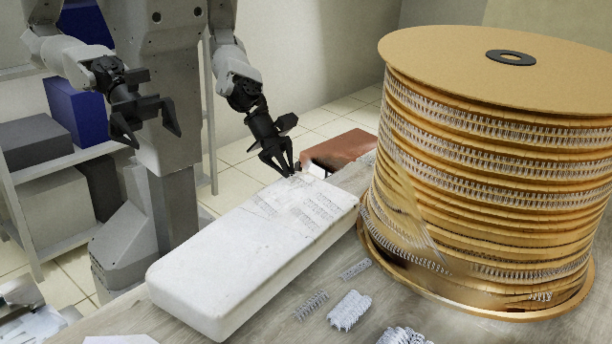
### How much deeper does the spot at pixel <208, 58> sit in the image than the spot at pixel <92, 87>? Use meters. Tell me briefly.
By about 1.290 meters.

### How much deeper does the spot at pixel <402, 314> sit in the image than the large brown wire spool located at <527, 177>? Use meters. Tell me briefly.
By about 0.116 meters.

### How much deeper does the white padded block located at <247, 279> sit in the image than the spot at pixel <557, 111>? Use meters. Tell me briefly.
By about 0.143 meters.

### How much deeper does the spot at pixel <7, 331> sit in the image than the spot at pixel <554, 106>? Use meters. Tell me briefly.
By about 0.974 meters.

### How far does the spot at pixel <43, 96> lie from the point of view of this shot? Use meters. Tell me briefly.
2.196 meters.

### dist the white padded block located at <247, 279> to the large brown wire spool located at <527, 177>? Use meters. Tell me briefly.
~0.491 meters

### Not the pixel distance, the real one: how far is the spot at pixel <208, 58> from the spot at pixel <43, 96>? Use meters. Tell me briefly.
Around 0.806 meters.

